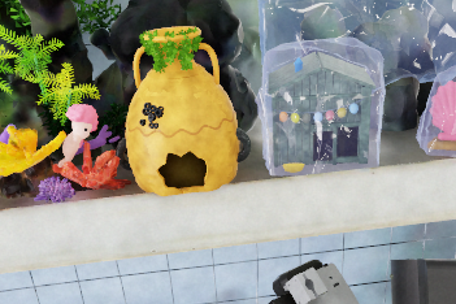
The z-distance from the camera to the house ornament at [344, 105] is 35.7 cm.
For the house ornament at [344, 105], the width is 8.0 cm.
